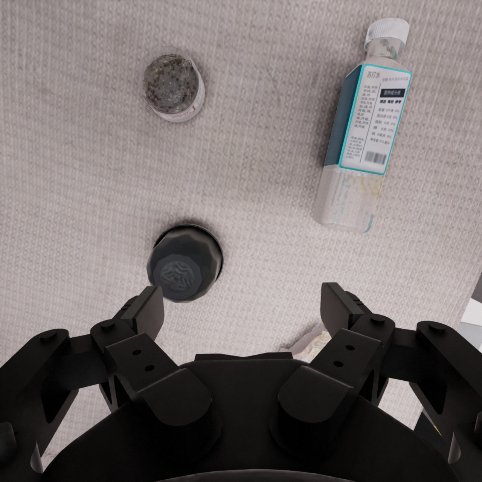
Query: what's the side-to-side gap from the fingers to the point at (x=322, y=35)
[1] 3.3 inches right
[2] 3.3 inches left
Result: 1
Query: Can you confirm the jaws are lined up with the clear plastic bottle at (x=356, y=202) to within 2 inches?
[1] No
[2] Yes
Result: 1
Query: Looking at the gripper, is the small round jar at (x=159, y=80) off to its left or its right?
[1] right
[2] left
Result: 2
Query: Do we move right or left to line up with the point at (x=229, y=124)?
[1] right
[2] left
Result: 2
